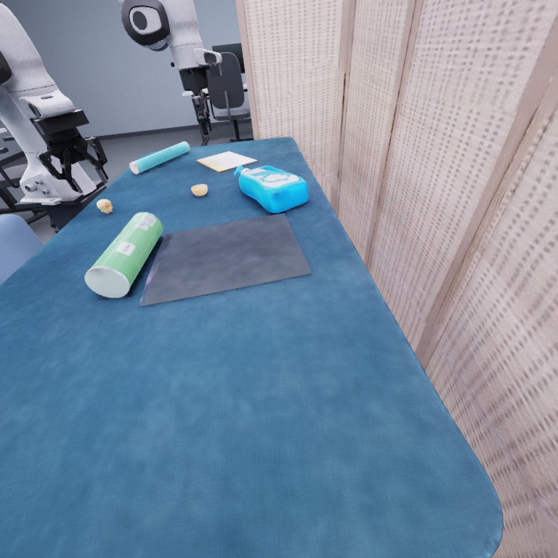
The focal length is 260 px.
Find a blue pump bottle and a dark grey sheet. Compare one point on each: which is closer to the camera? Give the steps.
Blue pump bottle: at (276, 190), depth ≈ 61.3 cm
Dark grey sheet: at (176, 257), depth ≈ 53.4 cm
Depths: 53.4 < 61.3
Answer: dark grey sheet
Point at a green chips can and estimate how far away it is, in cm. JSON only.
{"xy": [144, 239], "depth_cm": 50.9}
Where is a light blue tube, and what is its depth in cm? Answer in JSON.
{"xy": [181, 149], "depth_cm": 113.2}
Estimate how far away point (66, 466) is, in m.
0.265
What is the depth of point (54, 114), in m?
0.524
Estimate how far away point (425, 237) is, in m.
0.700
